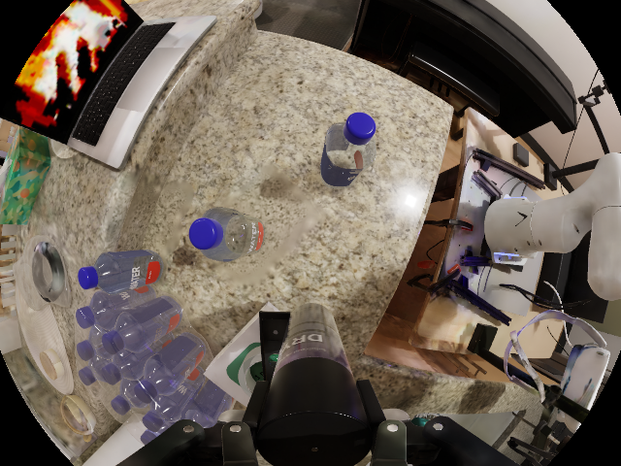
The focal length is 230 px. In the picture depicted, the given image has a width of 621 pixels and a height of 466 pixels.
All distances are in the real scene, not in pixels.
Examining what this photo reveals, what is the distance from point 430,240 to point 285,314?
1235 mm

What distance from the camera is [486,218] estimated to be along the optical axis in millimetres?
444

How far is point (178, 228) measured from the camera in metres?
0.371

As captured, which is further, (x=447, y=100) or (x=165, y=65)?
(x=447, y=100)

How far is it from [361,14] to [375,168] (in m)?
1.246

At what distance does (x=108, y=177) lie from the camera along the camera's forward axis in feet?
0.830

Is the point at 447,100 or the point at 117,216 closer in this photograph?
the point at 117,216

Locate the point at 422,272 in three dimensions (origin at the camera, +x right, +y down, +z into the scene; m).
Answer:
(0.670, 0.235, 1.241)

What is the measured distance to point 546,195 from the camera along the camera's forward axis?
0.513 m

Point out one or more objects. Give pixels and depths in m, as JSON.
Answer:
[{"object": "virtual reality headset", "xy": [520, 351], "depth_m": 0.294}, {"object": "spray can", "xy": [312, 335], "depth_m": 0.147}, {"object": "loose water bottle", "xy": [237, 242], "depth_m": 0.236}]

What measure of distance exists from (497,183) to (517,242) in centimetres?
23.3

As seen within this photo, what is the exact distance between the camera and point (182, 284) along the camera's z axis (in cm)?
37.0

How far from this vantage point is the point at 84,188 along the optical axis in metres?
0.251

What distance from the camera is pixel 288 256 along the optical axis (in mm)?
375

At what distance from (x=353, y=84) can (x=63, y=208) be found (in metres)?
0.623

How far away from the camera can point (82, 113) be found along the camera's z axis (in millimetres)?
239

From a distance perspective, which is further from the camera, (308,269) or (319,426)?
(308,269)

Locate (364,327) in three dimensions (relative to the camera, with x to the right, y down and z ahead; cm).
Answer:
(9.6, 16.8, 37.6)
